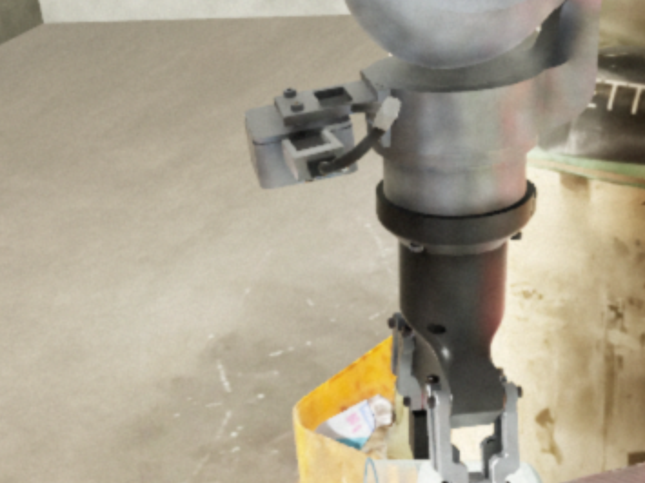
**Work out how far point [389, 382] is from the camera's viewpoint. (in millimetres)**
About 1553 mm.

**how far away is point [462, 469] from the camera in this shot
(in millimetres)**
About 504 mm.

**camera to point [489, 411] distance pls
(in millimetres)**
About 498 mm.

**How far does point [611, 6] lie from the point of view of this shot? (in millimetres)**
About 873 mm.

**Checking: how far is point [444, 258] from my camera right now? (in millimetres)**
About 490 mm.

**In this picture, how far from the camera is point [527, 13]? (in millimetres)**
About 437 mm.

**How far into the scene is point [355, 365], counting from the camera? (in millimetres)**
About 1483 mm.

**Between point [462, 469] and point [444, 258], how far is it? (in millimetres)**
About 97 mm.

